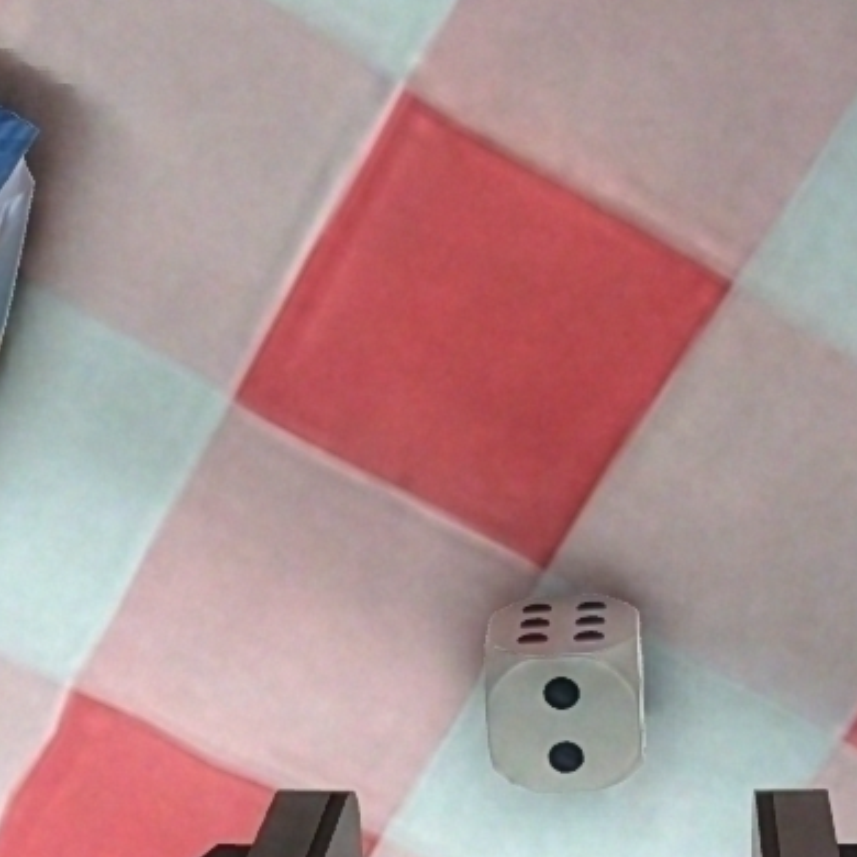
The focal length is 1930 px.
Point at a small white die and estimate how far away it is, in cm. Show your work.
Position in the image: (532, 713)
Endpoints: (561, 595), (568, 790)
Size in pixels = sqrt((568 - 561)^2 + (790 - 595)^2) = 195 px
Physical size: about 2.3 cm
Depth = focal length * physical size / size in pixels = 1930 * 2.3 / 195 = 22.8 cm
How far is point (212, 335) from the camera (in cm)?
21.4
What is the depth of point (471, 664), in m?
0.228
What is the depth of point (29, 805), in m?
0.234
